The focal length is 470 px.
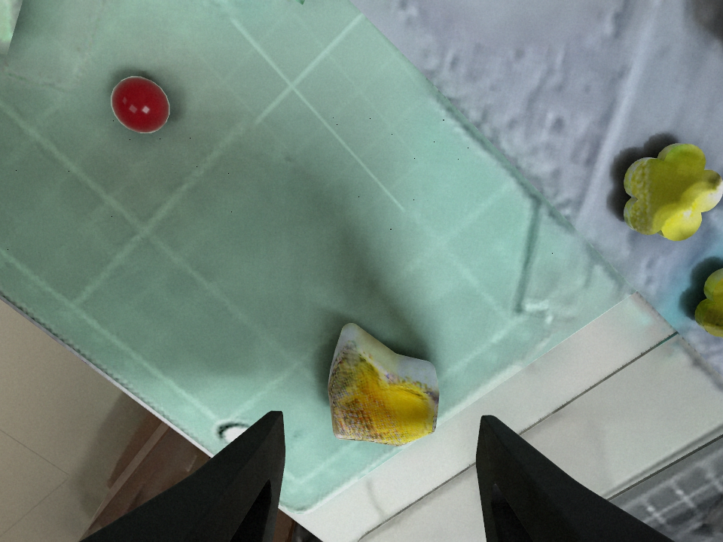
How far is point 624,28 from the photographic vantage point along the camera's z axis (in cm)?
9.1

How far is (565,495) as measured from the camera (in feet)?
0.225

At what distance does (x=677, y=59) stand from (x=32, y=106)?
0.134 metres

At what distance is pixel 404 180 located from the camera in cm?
10.7

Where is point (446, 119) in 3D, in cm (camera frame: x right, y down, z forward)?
(1.8, -3.3, 10.1)

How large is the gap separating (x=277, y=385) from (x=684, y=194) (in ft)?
0.354

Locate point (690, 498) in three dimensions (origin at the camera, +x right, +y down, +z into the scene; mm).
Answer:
(101, 70, 141)

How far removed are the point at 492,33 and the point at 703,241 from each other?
0.069 meters

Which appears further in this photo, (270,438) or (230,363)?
(230,363)

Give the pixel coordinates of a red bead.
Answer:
[135, 114]

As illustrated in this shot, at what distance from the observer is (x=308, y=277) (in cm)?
11.7

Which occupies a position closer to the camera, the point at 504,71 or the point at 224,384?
the point at 504,71

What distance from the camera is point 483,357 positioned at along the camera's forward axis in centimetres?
12.4

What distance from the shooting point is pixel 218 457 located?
0.081 meters

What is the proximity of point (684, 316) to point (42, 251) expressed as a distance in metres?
0.158

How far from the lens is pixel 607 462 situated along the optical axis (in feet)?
0.453

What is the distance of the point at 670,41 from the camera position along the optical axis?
9.2 cm
